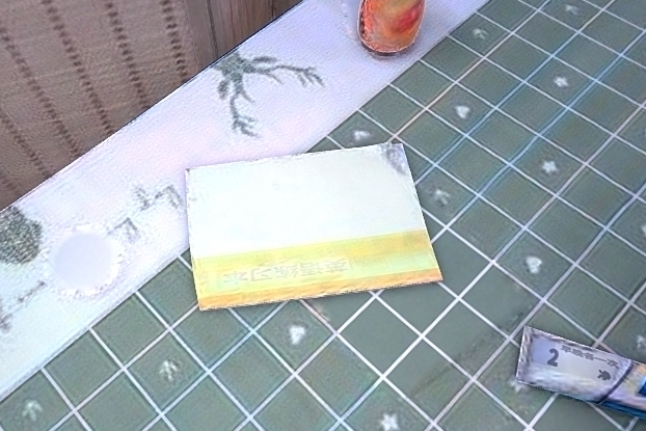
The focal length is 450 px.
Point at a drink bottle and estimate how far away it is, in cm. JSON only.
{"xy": [387, 4], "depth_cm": 44.2}
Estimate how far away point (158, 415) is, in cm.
35.3
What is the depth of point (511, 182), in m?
0.422
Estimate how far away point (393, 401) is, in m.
0.349
